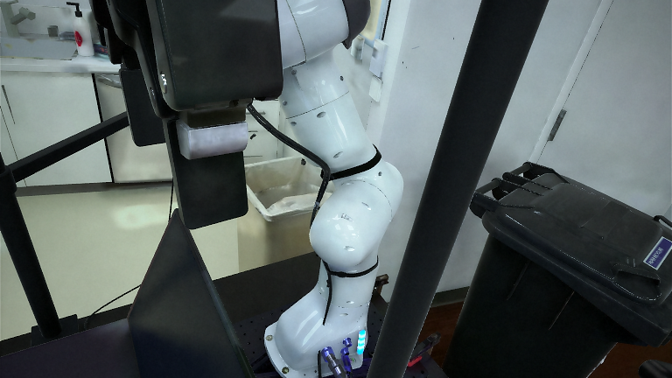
- Depth of the clamp at pixel (425, 346) from the viewer?
A. 183.3 cm B. 42.8 cm C. 20.7 cm D. 88.6 cm
- D. 88.6 cm
- In this image, which is closer: pixel (359, 28) or pixel (512, 165)?
A. pixel (359, 28) B. pixel (512, 165)
- A. pixel (359, 28)
- Straight-line distance, pixel (156, 363) to the clamp at pixel (425, 346)?
A. 11.4 cm B. 56.0 cm C. 33.0 cm D. 19.4 cm
- B. 56.0 cm
- What's the distance from my viewpoint to pixel (200, 354)?
A. 49.6 cm B. 159.4 cm C. 27.7 cm D. 88.9 cm
- A. 49.6 cm
- Which sits closer to the camera, pixel (301, 192) or pixel (598, 283), in this frame?
A. pixel (598, 283) B. pixel (301, 192)
- A. pixel (598, 283)
- Which has the lower depth value, pixel (465, 311) or pixel (156, 363)?
A. pixel (465, 311) B. pixel (156, 363)
- B. pixel (156, 363)
